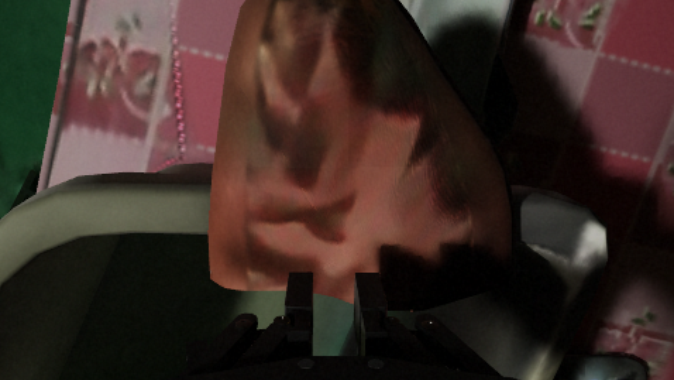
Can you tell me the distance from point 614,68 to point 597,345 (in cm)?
25.2

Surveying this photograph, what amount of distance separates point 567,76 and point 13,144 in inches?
42.28

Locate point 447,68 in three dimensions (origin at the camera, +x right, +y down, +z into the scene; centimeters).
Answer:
(8.2, -9.0, 49.9)

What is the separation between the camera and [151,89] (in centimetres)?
53.1

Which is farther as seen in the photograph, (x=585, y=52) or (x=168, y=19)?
(x=585, y=52)

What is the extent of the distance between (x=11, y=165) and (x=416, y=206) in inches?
47.68

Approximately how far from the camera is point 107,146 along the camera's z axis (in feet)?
1.759

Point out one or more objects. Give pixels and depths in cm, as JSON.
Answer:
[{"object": "reddish-brown cloth", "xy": [310, 45], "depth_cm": 24.5}]

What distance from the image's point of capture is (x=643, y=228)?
60.1 centimetres

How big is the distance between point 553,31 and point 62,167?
41.5 centimetres

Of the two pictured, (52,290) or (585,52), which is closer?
(52,290)

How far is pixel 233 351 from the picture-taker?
0.166 m

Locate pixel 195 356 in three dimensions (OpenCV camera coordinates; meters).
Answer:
(-0.036, 0.042, 0.165)

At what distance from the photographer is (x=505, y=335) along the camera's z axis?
1.170 ft

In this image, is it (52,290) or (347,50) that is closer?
(347,50)

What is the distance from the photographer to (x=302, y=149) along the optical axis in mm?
250

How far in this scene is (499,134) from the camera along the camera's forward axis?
1.717ft

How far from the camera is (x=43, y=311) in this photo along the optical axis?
379mm
